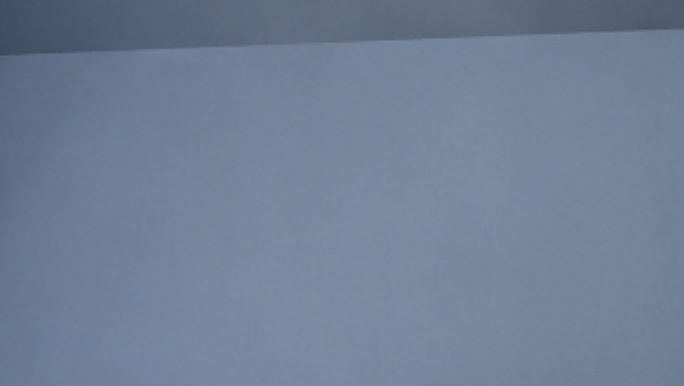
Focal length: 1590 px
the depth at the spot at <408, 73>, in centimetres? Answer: 44.4 centimetres
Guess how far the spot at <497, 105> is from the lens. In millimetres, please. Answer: 436 millimetres
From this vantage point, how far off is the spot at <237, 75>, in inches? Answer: 17.7 inches
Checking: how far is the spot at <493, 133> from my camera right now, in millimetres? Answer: 432 millimetres
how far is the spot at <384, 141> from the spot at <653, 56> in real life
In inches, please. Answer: 3.1 inches
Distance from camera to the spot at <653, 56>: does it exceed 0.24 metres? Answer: yep
